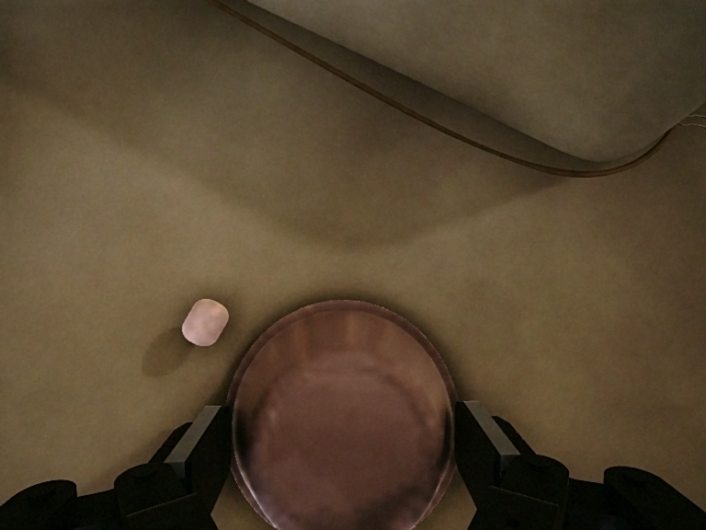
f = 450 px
Input: ok so the spot at pixel (227, 364) and the spot at pixel (359, 430), which one is further away from the camera in this shot
A: the spot at pixel (359, 430) B: the spot at pixel (227, 364)
Output: B
Input: Guess how far the spot at pixel (668, 414) is from the lens.
A: 16.7 cm B: 9.5 cm
Output: A
Input: Depth of the spot at pixel (354, 315) from the viewer?
A: 15.1 cm B: 9.8 cm
Output: A
